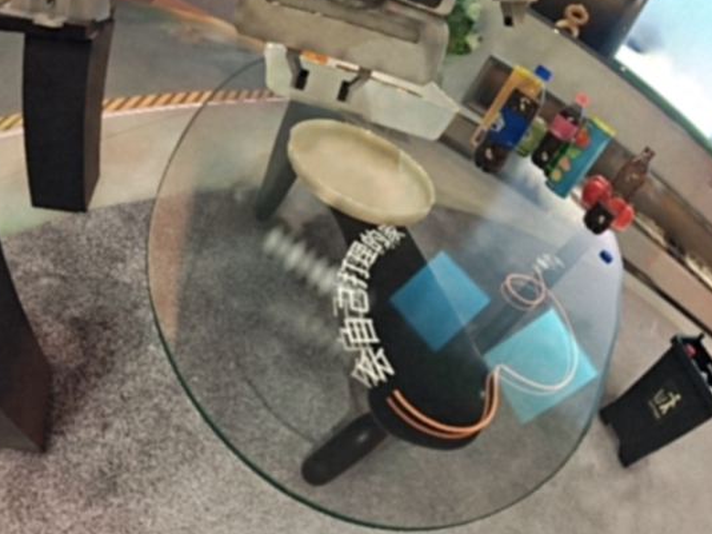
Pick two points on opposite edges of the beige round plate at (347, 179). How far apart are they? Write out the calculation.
True span ≈ 19.2 cm
Edge pixels: (288, 137), (430, 208)
Span in pixels = √((430 − 288)² + (208 − 137)²) = 159 px
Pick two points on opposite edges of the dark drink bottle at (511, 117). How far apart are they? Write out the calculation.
True span ≈ 6.2 cm
Edge pixels: (498, 109), (527, 128)
Span in pixels = √((527 − 498)² + (128 − 109)²) = 35 px
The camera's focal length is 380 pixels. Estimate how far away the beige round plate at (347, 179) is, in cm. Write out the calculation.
Depth = focal length × true span ÷ span in pixels = 380 × 19.2 ÷ 159 = 45.9 cm
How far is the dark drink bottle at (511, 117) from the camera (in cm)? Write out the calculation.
Depth = focal length × true span ÷ span in pixels = 380 × 6.2 ÷ 35 = 67.3 cm
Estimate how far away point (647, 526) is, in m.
0.58
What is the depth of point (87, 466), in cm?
29.3
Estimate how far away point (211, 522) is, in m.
0.34
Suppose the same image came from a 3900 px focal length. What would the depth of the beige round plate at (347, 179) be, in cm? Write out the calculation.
Depth = focal length × true span ÷ span in pixels = 3900 × 19.2 ÷ 159 = 470.9 cm
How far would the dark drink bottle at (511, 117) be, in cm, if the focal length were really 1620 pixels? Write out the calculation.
Depth = focal length × true span ÷ span in pixels = 1620 × 6.2 ÷ 35 = 287.0 cm
